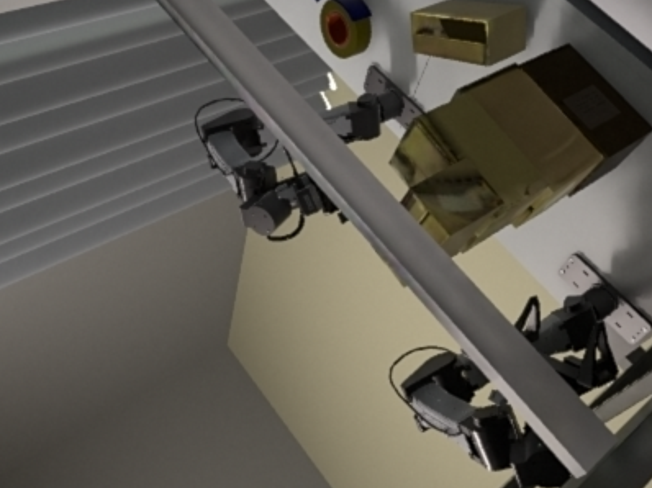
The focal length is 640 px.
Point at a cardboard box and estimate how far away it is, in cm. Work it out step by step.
Position in the image: (520, 112)
Edges: (497, 70), (561, 199)
Apparent size = √((561 − 497)² + (199 − 70)²) = 144 px
Physical size ≈ 22.0 cm
Depth = focal length × physical size ÷ apparent size = 640 × 22.0 ÷ 144 = 97.8 cm
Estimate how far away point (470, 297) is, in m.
0.666
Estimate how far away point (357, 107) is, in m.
1.370
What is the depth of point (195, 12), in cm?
80.8
